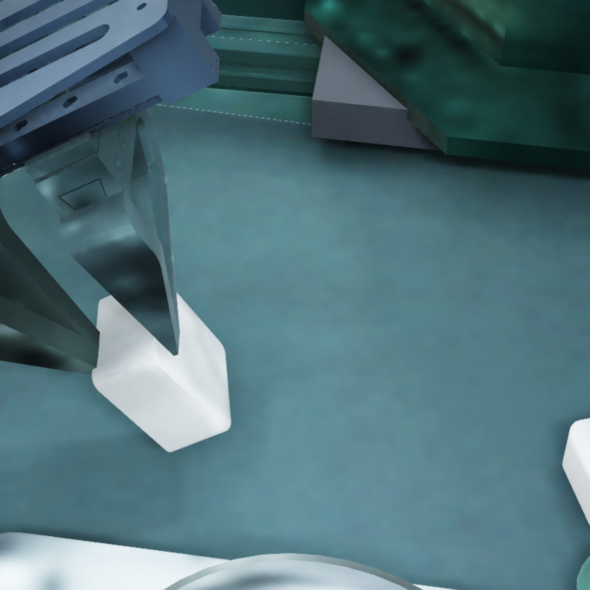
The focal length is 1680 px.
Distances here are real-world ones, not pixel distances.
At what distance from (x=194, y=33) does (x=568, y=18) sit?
0.728ft

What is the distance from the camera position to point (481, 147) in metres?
0.595

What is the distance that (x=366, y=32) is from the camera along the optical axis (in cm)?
62.7

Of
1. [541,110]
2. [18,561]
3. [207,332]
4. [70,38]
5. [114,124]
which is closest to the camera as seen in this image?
[70,38]

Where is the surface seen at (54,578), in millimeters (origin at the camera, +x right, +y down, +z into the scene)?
(-67, 79, 471)

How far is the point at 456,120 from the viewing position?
59.8 centimetres

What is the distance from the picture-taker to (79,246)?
43.4 cm

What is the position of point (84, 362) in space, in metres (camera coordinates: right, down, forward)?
(-0.061, 0.019, 0.486)

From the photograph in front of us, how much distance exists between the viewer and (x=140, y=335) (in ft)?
1.607

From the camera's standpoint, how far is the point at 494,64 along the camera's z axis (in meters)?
0.617

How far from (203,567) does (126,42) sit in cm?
15.7

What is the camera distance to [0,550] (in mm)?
477

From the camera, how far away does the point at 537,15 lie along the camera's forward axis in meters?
0.595

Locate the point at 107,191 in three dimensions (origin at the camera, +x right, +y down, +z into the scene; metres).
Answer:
(-0.048, -0.027, 0.432)

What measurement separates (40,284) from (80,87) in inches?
3.12

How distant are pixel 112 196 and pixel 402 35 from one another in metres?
0.224

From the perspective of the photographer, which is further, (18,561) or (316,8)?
(316,8)

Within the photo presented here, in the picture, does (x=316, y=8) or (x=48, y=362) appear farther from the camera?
(x=316, y=8)

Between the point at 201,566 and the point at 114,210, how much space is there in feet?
0.358

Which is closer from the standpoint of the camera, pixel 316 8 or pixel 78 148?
pixel 78 148

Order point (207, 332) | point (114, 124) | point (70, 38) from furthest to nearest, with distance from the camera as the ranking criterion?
point (207, 332)
point (114, 124)
point (70, 38)

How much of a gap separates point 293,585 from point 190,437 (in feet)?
0.331

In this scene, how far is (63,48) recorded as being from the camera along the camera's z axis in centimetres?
41.5
